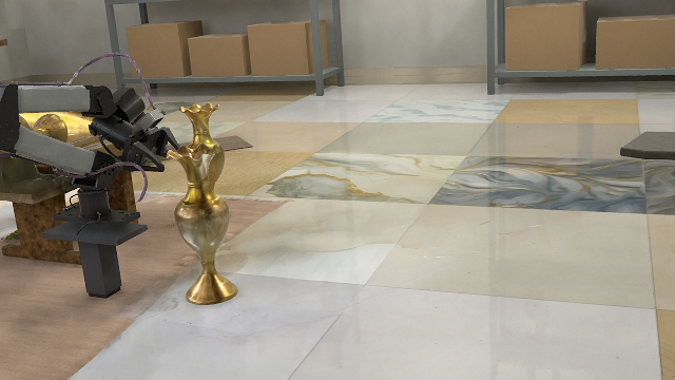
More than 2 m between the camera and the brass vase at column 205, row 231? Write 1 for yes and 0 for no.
0

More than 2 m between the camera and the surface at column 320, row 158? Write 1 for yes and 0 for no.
1

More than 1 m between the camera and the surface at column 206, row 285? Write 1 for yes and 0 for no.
1

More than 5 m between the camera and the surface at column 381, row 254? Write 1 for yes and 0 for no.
0

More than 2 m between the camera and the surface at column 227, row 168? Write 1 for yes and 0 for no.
1

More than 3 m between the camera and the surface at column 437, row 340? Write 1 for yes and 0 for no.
0

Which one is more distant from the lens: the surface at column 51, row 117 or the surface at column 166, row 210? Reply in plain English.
The surface at column 166, row 210 is farther.

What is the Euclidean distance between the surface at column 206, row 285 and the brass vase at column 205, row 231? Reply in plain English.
roughly 0.14 m

